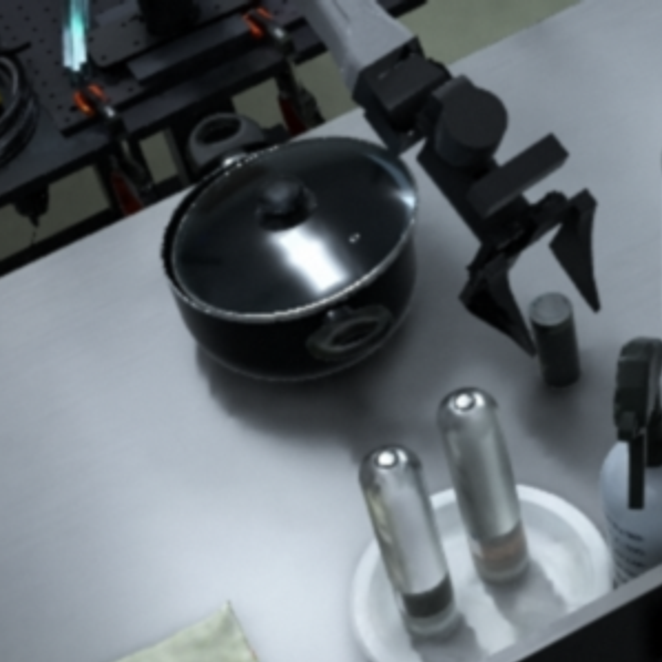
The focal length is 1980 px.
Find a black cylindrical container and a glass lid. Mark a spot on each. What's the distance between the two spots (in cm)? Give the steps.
Black cylindrical container: at (559, 364), depth ~ 183.1 cm
Glass lid: at (286, 218), depth ~ 186.2 cm
Gap across the image ~ 29.0 cm
Depth gap = 186.2 - 183.1 = 3.1 cm
Straight-line distance = sqrt(gap across the image**2 + depth gap**2) = sqrt(29.0**2 + 3.1**2) = 29.2 cm
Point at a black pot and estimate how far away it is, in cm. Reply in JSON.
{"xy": [326, 337], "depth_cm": 179.8}
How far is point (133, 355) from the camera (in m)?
1.979
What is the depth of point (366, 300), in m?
1.850
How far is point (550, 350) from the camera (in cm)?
181.8
